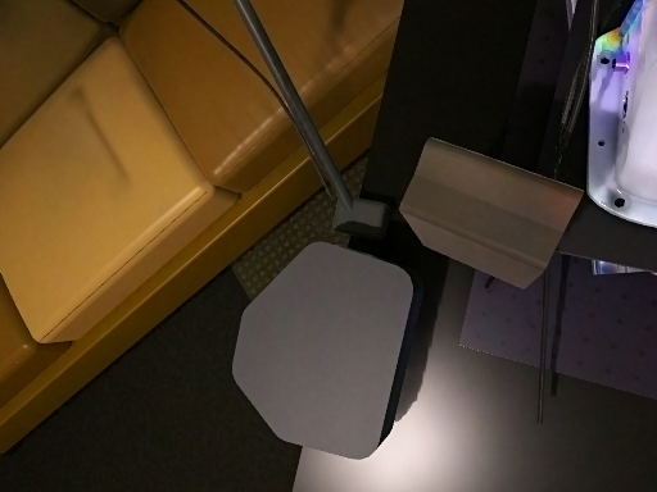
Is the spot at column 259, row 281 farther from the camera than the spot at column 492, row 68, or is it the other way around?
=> the spot at column 259, row 281
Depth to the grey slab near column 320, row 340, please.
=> about 54.5 cm
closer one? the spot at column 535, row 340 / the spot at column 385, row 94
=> the spot at column 535, row 340
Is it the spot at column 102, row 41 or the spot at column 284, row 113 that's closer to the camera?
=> the spot at column 284, row 113
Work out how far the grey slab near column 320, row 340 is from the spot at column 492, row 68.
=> about 36.5 cm
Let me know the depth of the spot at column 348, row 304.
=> about 53.8 cm
